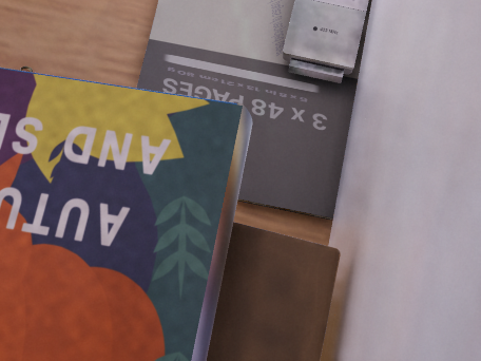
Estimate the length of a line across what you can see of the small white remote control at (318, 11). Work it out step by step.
True size ≈ 4.3 cm
Edge pixels: (293, 6), (363, 22)
Apparent size = √((363 - 293)² + (22 - 6)²) = 72 px
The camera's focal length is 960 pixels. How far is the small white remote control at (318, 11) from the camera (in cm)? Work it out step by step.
Depth = focal length · true size / apparent size = 960 · 4.3 / 72 = 57.3 cm
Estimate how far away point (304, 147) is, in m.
0.57
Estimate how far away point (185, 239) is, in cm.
33.7
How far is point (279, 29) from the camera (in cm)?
59.3
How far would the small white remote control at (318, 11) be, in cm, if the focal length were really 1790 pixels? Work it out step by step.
Depth = focal length · true size / apparent size = 1790 · 4.3 / 72 = 106.9 cm
